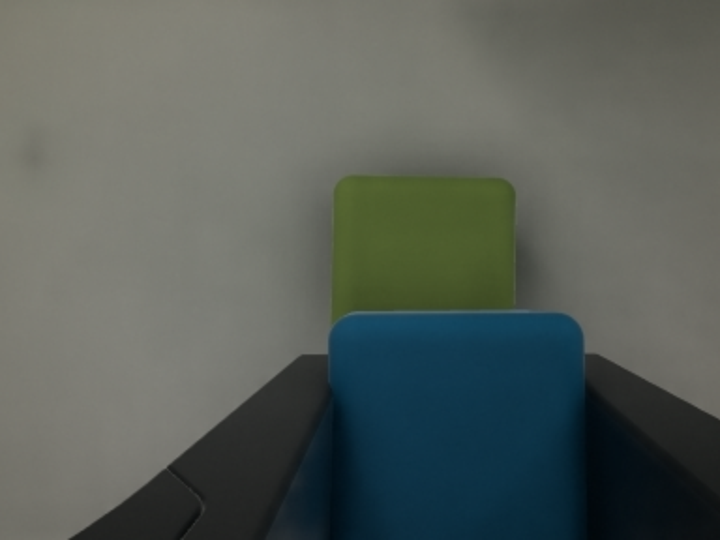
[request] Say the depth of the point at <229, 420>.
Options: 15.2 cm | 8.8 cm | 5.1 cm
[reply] 8.8 cm
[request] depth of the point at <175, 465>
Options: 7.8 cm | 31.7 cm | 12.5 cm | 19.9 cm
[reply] 7.8 cm
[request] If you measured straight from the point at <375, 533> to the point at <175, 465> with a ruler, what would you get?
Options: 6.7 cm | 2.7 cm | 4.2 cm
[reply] 2.7 cm
